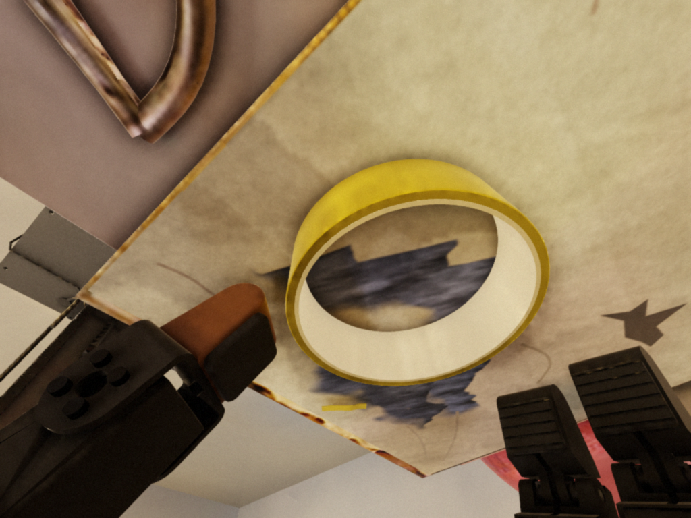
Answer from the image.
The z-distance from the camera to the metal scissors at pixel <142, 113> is 0.081 metres.
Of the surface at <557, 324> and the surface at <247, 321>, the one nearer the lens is the surface at <247, 321>.
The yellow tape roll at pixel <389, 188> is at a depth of 0.074 metres.
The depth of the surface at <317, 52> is 0.074 metres.
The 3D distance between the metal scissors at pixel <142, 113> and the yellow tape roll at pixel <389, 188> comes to 0.070 metres.
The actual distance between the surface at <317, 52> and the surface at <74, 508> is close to 0.114 metres.
